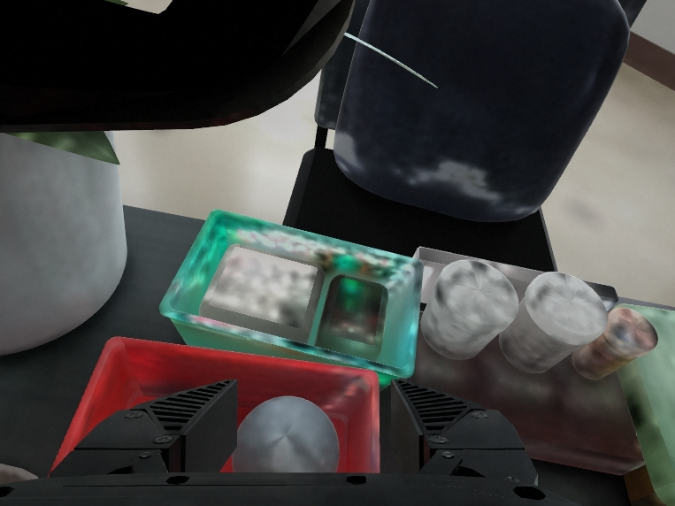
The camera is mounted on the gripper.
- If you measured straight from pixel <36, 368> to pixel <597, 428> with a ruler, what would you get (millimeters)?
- 351 millimeters.
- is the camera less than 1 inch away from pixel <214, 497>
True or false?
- False.
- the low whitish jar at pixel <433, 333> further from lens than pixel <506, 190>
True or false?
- False.
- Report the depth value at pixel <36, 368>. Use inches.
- 11.1 inches.
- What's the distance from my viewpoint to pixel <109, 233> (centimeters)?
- 28.0 centimeters.
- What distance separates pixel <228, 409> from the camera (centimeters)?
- 17.5 centimeters.
